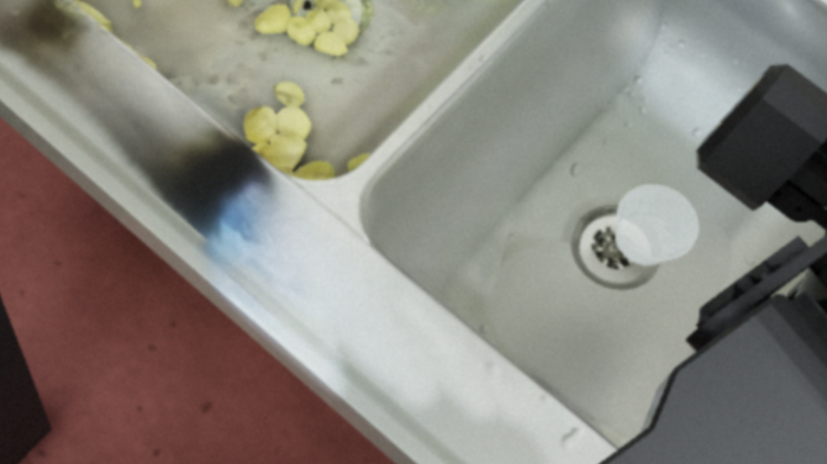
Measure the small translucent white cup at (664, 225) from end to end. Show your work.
Real size ≈ 7.1 cm
Opposite edges: (615, 225), (699, 225)
Apparent size = 699 − 615 = 84 px
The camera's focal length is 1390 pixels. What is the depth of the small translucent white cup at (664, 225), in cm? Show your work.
Distance from the camera = focal length × real size ÷ apparent size = 1390 × 7.1 ÷ 84 = 117.5 cm
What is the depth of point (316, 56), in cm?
128.0
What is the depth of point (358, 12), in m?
1.303
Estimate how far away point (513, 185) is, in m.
1.219
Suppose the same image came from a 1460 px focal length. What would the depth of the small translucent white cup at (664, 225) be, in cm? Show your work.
Distance from the camera = focal length × real size ÷ apparent size = 1460 × 7.1 ÷ 84 = 123.4 cm
